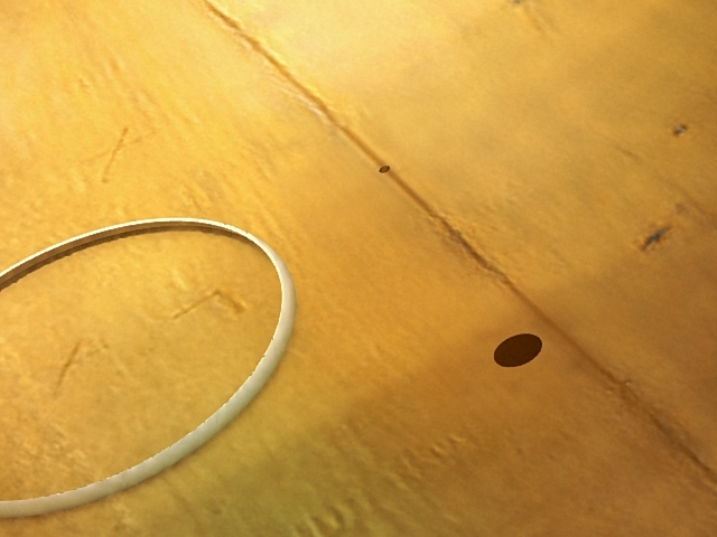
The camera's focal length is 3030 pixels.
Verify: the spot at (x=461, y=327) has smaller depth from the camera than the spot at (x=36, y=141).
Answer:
Yes
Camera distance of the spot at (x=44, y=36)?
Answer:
Looks like 65.2 centimeters.
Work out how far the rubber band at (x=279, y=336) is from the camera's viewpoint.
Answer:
The depth is 53.2 centimeters.
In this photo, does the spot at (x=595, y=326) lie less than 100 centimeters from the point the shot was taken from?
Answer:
Yes
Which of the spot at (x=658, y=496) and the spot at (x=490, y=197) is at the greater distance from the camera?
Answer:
I'd go with the spot at (x=490, y=197).
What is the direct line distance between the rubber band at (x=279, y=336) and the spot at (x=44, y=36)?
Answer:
About 14.6 centimeters.
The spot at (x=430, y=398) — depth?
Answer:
That's 50.8 centimeters.
